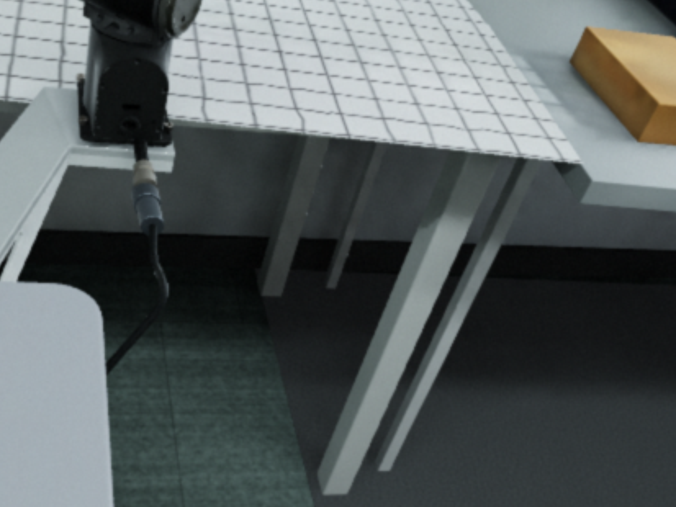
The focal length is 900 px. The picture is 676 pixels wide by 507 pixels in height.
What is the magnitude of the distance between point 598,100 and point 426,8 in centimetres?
25.4

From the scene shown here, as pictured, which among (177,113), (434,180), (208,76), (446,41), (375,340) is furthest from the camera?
(434,180)

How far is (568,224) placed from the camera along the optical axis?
6.708ft

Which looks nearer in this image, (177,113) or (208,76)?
(177,113)

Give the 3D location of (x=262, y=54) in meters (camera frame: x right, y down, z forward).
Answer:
(-0.083, -0.219, 0.986)

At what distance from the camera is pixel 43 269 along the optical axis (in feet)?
5.580

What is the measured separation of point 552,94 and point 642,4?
43.3 cm

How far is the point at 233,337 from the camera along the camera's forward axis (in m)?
1.702

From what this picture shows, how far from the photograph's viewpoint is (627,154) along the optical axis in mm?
1022

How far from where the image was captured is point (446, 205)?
1.119 m

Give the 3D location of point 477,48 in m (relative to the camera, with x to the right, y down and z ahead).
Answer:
(0.172, -0.257, 1.142)

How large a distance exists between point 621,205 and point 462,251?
3.310ft

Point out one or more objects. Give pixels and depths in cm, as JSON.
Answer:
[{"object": "orange box", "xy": [630, 62], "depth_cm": 108.6}]

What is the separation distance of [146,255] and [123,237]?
6.8 cm

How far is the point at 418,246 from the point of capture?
1.187 m

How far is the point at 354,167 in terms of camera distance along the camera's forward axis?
5.809 feet

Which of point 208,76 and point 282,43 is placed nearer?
point 208,76

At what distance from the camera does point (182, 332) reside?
1675 mm
